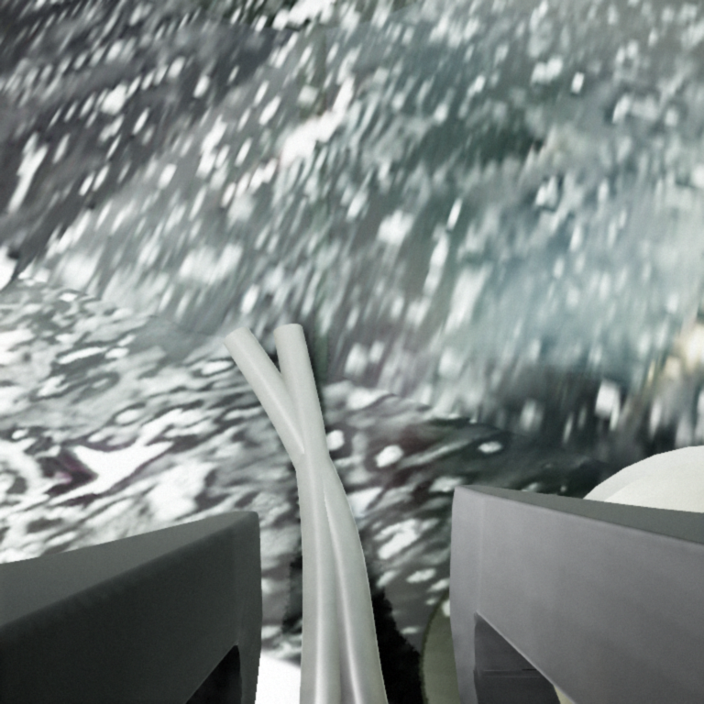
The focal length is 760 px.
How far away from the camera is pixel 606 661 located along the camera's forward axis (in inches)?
1.35

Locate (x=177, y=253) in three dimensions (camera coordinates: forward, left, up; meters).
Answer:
(0.174, 0.040, 0.023)

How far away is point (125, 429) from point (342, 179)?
7.7cm

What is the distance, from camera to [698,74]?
0.20 m

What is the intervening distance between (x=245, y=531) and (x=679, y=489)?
0.250 feet

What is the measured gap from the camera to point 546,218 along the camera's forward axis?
17.9cm

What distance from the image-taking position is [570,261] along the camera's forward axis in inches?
6.88

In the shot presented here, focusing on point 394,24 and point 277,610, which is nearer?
point 277,610

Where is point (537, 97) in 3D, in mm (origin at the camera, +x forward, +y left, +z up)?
(192, -47, 64)

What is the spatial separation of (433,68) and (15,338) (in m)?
0.12

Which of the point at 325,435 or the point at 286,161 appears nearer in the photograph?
the point at 325,435

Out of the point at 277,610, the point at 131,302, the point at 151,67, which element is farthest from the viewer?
the point at 151,67

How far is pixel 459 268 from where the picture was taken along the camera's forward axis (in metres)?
0.17

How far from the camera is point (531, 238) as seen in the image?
0.18m

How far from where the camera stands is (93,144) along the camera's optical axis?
7.26 inches

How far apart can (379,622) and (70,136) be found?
0.13m

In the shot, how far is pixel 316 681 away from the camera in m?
0.13
